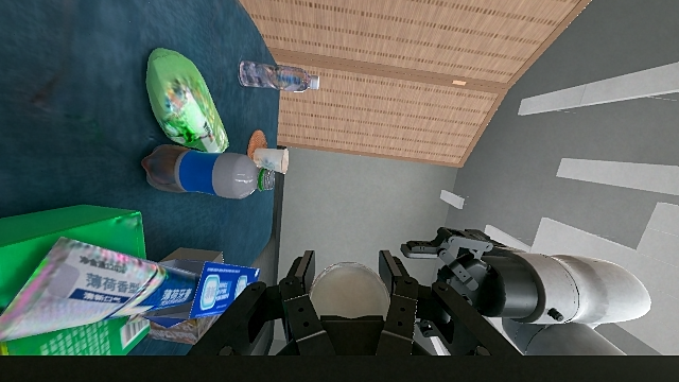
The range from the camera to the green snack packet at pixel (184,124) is 27.6 centimeters.
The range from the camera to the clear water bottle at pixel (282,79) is 48.1 centimeters.
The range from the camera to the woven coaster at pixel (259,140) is 63.0 centimeters.
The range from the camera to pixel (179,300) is 23.3 centimeters.
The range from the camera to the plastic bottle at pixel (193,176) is 26.7 centimeters.
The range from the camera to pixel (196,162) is 26.8 centimeters.
